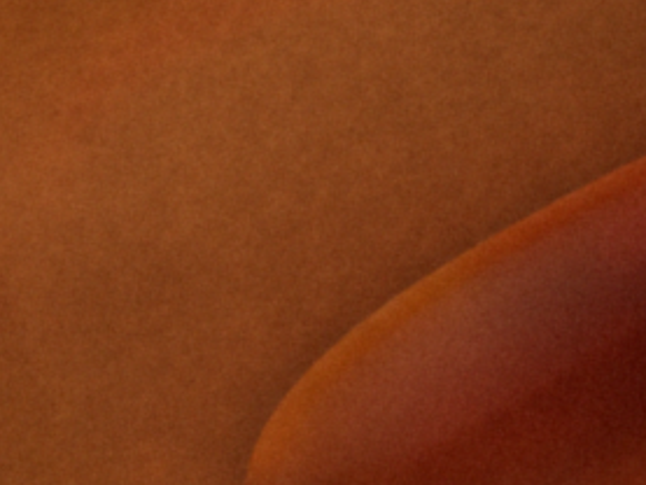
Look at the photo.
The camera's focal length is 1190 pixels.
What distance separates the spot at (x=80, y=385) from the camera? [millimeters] 148 mm.
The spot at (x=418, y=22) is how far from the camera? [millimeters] 158 mm.
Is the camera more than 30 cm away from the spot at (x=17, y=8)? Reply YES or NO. NO.
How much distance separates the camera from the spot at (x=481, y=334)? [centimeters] 12 cm.
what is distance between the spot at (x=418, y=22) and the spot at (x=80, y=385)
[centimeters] 6 cm.
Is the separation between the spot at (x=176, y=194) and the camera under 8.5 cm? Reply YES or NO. NO.
